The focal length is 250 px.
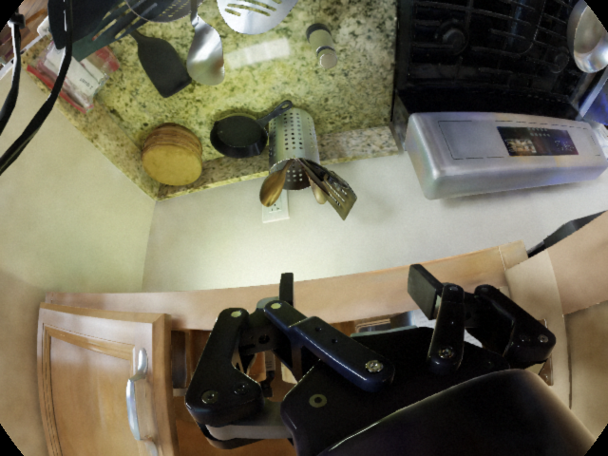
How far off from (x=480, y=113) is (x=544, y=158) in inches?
8.07

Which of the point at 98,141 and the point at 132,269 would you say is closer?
the point at 98,141

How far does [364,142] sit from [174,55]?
1.720 feet

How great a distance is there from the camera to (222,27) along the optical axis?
1.189 feet

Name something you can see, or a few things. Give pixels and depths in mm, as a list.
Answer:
- metal utensil holder (305, 121): 569 mm
- black spatula (169, 79): 432 mm
- black round pan (223, 137): 642 mm
- stove grate (534, 76): 397 mm
- steel serving spoon (208, 55): 224 mm

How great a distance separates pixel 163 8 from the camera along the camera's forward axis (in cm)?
19.6

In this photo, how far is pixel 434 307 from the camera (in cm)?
12.2

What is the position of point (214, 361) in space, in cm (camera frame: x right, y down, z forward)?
(-3.1, 4.6, 7.4)

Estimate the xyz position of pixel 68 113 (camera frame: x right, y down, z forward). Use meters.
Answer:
(-0.540, -0.263, 0.345)

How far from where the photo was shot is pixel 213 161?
0.715 meters

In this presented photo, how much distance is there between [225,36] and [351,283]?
1.675 feet

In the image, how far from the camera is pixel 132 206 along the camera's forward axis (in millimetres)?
609

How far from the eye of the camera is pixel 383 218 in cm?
56.4

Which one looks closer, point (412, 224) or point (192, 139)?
point (412, 224)

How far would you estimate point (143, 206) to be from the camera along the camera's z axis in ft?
2.173

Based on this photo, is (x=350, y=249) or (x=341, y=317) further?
(x=350, y=249)

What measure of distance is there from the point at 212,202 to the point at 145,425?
0.590 m

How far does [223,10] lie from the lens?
0.656 feet
